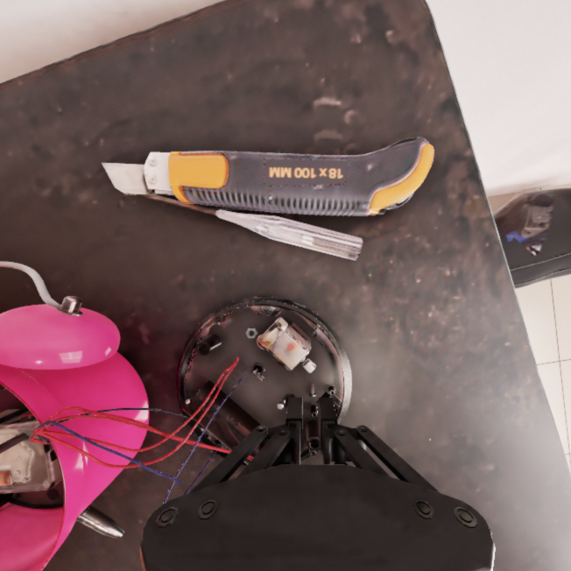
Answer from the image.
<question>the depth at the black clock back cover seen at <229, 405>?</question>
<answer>approx. 14.0 cm</answer>
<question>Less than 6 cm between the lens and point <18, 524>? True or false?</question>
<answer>false</answer>
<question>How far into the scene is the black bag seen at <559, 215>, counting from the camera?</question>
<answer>approx. 56.4 cm</answer>
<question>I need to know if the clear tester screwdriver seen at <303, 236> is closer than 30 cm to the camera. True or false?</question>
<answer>true</answer>
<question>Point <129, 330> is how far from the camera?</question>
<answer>approx. 15.8 cm</answer>
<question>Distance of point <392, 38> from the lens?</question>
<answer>approx. 13.9 cm</answer>
